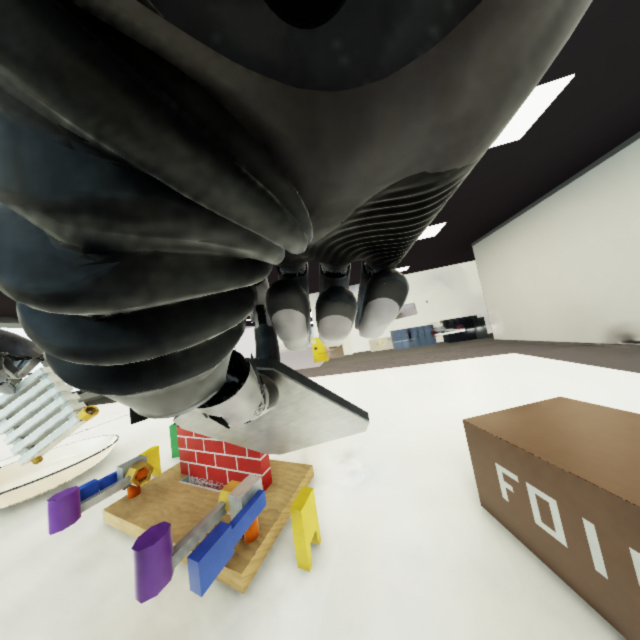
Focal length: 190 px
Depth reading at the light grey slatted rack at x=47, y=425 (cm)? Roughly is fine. The depth is 32 centimetres.
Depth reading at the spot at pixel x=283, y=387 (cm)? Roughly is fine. The depth is 9 centimetres.
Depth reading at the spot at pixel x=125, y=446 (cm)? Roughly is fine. The depth is 43 centimetres.
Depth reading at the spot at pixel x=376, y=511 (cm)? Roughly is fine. The depth is 18 centimetres.
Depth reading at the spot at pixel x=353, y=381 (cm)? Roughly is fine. The depth is 67 centimetres.
